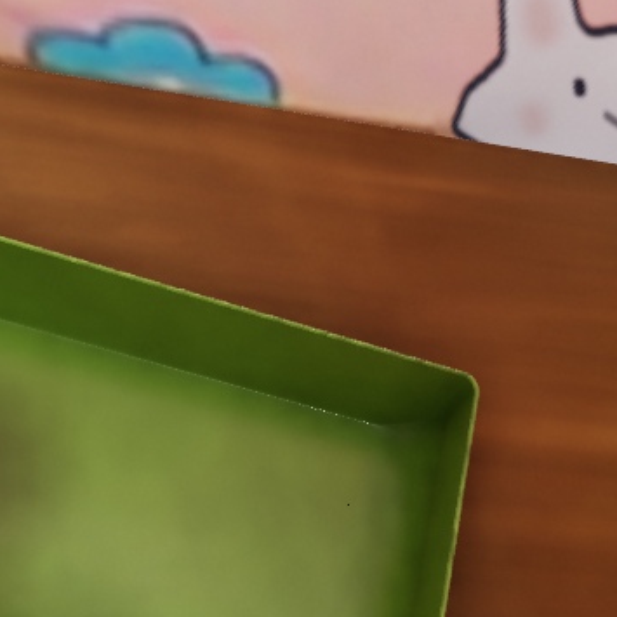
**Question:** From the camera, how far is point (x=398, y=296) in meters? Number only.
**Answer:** 0.368

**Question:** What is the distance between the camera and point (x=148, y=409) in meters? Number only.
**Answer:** 0.330

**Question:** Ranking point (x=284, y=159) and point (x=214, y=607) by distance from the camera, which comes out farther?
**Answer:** point (x=284, y=159)

